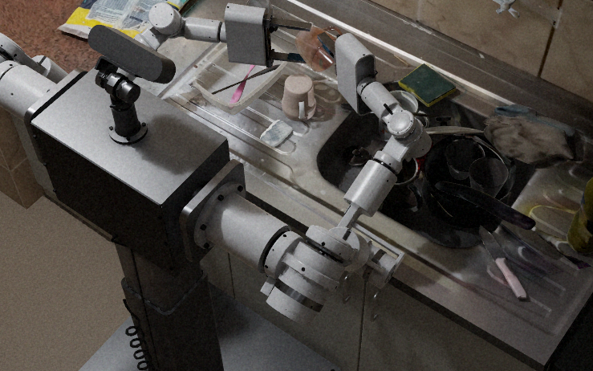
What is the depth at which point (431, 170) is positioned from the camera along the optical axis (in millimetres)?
2327

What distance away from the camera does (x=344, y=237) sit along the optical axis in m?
1.719

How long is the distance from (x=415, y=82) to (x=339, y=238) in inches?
34.43

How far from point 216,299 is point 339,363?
387mm

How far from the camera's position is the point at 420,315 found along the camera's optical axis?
7.000 ft

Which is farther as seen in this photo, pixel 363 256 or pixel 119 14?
pixel 119 14

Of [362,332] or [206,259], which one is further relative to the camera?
[206,259]

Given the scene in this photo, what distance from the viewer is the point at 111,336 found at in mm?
2640

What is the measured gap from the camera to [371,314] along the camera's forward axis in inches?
87.37

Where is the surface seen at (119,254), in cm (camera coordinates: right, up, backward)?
(-35.7, -13.9, -195.1)

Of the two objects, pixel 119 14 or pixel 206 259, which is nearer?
pixel 119 14

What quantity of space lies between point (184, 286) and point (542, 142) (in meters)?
0.877

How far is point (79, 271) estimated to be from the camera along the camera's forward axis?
309.6 cm

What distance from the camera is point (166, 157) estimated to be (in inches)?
64.27

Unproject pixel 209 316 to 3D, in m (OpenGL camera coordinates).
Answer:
(-0.198, -0.299, -2.201)

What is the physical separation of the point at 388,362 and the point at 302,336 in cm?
32.3

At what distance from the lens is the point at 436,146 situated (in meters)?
2.259
